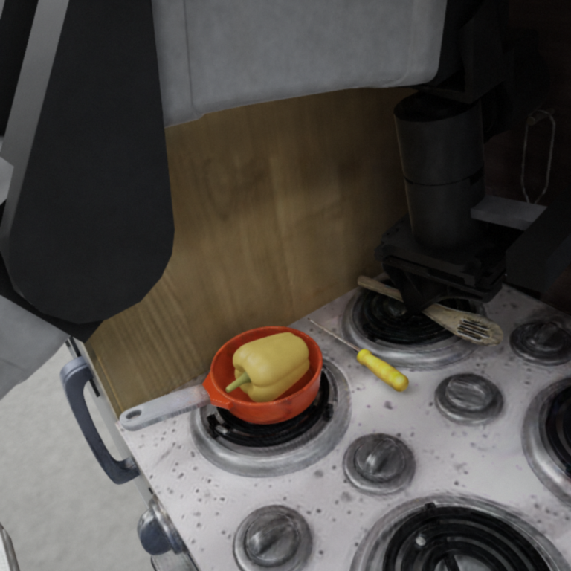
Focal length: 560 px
The yellow bell pepper seen at (284, 367) — how wide is it in reality?
(A) 2.4 inches
(B) 1.3 inches
(C) 8.2 inches
(D) 4.5 inches

A

So how far away from us is the yellow handled utensil seen at (379, 367) in this picture?
(A) 47.9 inches
(B) 18.6 inches
(C) 29.8 inches

B

Give me the depth of the wooden slotted spoon seen at (450, 323).
(A) 11.1 inches
(B) 19.4 inches
(C) 6.4 inches
(D) 33.8 inches

B

